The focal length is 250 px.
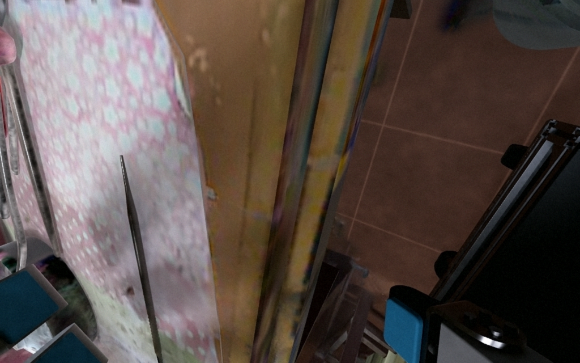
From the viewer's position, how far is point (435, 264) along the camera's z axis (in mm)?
726

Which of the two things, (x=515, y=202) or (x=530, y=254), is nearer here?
(x=530, y=254)

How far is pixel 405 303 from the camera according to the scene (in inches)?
4.37

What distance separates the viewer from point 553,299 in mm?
370

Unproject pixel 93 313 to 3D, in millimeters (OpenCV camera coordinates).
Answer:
(-135, 90, 174)

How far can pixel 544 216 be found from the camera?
34.6cm

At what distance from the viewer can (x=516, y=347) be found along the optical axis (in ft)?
0.257

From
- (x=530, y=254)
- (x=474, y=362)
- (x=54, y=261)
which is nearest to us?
(x=474, y=362)

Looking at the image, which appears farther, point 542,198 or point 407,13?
point 407,13

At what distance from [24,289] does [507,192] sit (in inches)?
23.20

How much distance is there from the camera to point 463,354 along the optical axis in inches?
3.37

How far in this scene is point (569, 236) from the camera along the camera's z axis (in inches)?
13.38

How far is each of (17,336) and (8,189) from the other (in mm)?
76

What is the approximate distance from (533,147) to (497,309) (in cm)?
27.3

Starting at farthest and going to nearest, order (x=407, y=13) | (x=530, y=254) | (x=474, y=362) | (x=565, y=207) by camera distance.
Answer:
(x=407, y=13)
(x=530, y=254)
(x=565, y=207)
(x=474, y=362)

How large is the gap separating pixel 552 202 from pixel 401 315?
379mm

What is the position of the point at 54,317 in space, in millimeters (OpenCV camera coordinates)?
(-144, 83, 154)

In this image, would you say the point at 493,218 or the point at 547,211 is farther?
the point at 493,218

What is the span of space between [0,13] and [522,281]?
588 mm

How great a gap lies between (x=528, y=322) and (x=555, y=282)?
0.273ft

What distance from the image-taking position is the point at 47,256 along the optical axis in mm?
166

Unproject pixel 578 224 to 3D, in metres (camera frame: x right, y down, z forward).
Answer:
(0.379, 0.057, 0.332)

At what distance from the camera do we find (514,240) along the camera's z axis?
0.370 m
